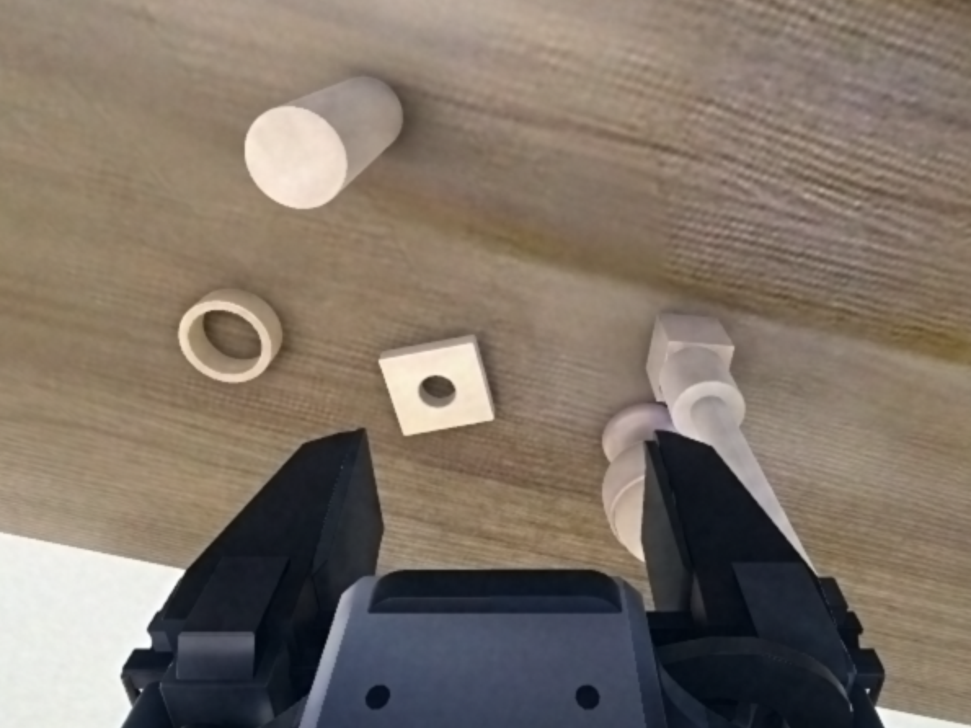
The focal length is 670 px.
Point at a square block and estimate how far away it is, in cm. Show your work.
Pixel: (475, 389)
Endpoints: (390, 394), (486, 376)
Apparent size = sqrt((486 - 390)**2 + (394 - 376)**2) = 98 px
True size ~ 4.6 cm
Depth = focal length * true size / apparent size = 670 * 4.6 / 98 = 31.4 cm
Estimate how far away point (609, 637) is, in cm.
5.6
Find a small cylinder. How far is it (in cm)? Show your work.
Pixel: (679, 386)
Endpoints: (665, 403), (732, 378)
Apparent size = sqrt((732 - 665)**2 + (403 - 378)**2) = 72 px
True size ~ 2.8 cm
Depth = focal length * true size / apparent size = 670 * 2.8 / 72 = 26.1 cm
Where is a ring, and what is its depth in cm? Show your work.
Pixel: (216, 368)
Endpoints: (197, 301), (264, 368)
Apparent size = sqrt((264 - 197)**2 + (368 - 301)**2) = 95 px
True size ~ 4.0 cm
Depth = focal length * true size / apparent size = 670 * 4.0 / 95 = 28.2 cm
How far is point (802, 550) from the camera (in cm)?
18.5
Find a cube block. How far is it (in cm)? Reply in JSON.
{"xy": [710, 335], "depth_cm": 29.0}
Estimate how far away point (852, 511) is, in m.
0.358
